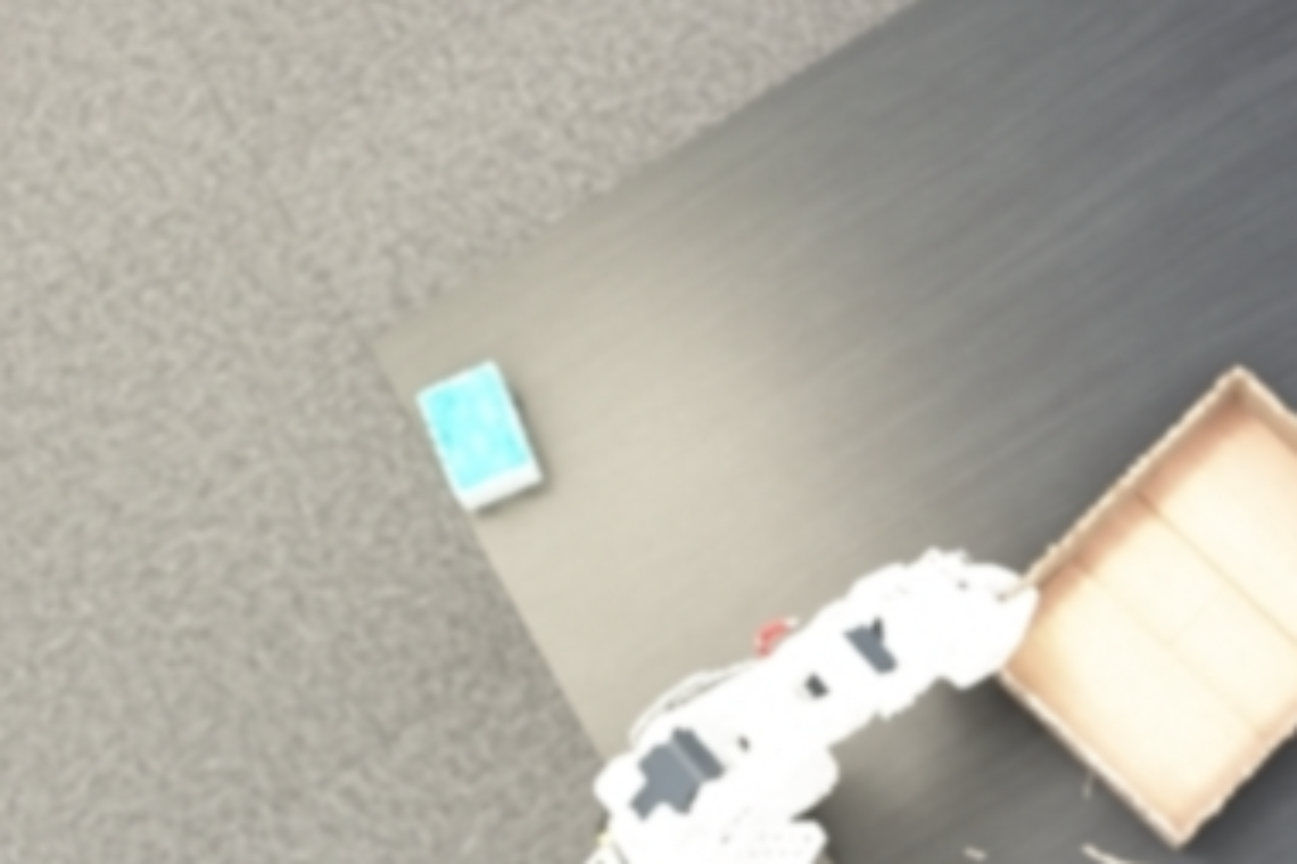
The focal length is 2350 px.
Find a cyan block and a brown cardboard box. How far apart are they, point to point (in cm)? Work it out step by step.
Cyan block: pixel (472, 421), depth ≈ 142.6 cm
Brown cardboard box: pixel (1124, 647), depth ≈ 137.6 cm
Offset in the image plane ≈ 41.1 cm
Depth offset = 142.6 - 137.6 = 5.0 cm
Straight-line distance = √(offset in the image plane² + depth offset²) = √(41.1² + 5.0²) = 41.4 cm
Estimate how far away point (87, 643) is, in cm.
192.6
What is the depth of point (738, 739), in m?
1.25
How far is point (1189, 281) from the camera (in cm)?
143.4
